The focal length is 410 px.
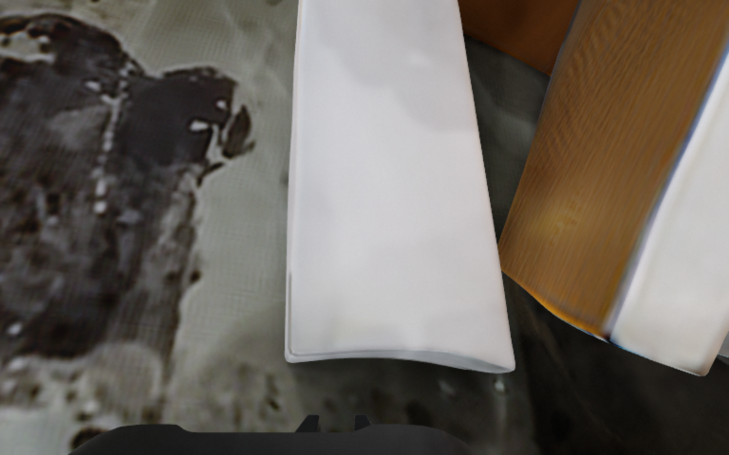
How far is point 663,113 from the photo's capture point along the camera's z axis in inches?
5.01

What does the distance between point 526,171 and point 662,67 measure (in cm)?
9.2

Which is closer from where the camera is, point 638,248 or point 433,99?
point 638,248

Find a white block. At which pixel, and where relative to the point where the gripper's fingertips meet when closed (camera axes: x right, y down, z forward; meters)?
(390, 263), offset (0.020, -0.055, 0.023)

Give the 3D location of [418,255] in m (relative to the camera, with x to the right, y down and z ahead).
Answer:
(0.022, 0.012, 0.172)

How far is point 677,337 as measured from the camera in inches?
4.52

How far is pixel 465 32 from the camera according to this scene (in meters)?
0.309

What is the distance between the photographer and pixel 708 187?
11.2 cm

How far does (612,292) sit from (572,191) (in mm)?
61

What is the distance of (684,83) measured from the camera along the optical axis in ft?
0.401

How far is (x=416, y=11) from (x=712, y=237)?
0.183 meters

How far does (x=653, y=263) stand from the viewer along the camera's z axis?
0.377 ft

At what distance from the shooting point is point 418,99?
0.676 feet

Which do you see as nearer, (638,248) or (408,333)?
(638,248)

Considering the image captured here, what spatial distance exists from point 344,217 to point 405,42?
110 millimetres

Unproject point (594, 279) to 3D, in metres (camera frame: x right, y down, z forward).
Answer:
(0.074, 0.017, 0.133)

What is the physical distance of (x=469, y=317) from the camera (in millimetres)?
167
